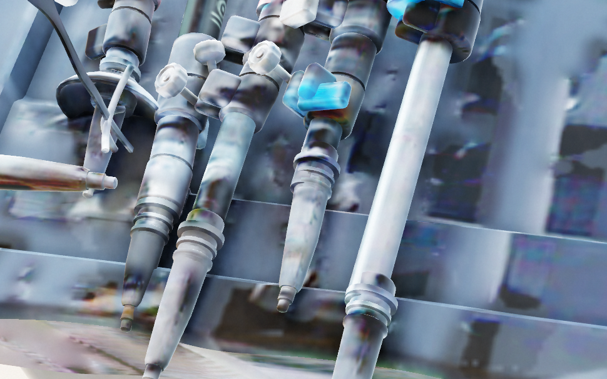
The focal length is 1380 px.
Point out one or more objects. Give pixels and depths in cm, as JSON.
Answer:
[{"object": "white pole", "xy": [443, 40], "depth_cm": 55.9}]

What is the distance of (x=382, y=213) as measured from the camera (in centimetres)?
51.3

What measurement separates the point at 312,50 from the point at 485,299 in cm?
15.2

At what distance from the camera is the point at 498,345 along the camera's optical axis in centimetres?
50.3

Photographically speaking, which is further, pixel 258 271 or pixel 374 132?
pixel 374 132

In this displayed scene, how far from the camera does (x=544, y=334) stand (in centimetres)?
50.3

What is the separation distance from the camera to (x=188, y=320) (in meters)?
0.517

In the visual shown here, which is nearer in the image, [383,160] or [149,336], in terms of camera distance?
[149,336]

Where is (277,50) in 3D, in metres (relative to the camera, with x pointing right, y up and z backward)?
(-0.010, 0.056, -0.554)

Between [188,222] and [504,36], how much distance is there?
0.570 ft

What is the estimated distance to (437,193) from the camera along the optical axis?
566 mm

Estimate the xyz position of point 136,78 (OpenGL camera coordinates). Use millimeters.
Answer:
(-71, 47, -590)

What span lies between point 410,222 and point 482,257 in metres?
0.032

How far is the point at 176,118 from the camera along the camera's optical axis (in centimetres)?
56.4

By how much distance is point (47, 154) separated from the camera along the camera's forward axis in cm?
58.3

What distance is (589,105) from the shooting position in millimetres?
583

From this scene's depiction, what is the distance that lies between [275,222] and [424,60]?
88mm

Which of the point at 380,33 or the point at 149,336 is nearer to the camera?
the point at 149,336
